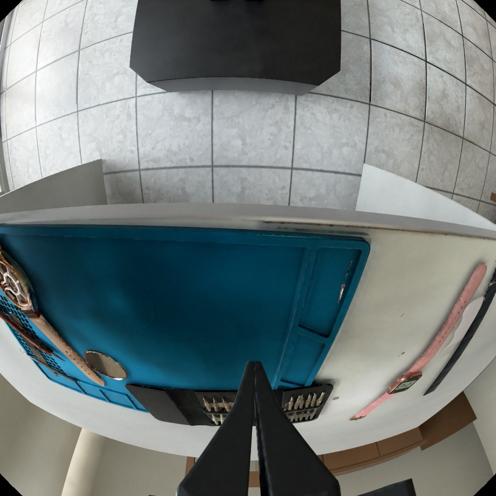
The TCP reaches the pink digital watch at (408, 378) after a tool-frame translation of 17.0 cm right, 10.0 cm down and 2.2 cm forward.
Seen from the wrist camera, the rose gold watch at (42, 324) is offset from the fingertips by 18.4 cm left.
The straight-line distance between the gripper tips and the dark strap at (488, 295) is 24.0 cm.
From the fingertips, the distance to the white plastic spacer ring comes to 18.9 cm.
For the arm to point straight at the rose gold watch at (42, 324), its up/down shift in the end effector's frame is 1.6 cm down.
